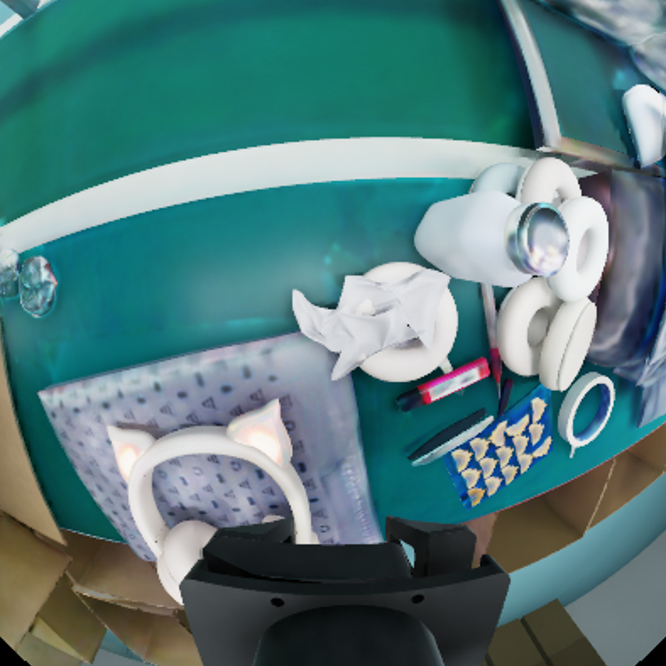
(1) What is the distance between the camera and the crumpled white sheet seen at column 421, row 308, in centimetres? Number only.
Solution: 23.0
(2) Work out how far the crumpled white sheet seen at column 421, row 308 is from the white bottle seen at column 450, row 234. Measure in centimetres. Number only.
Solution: 6.3
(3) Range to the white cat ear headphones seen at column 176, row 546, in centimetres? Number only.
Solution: 20.7
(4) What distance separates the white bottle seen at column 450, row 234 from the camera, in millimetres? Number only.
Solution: 187
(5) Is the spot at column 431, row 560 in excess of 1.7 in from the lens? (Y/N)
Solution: Y
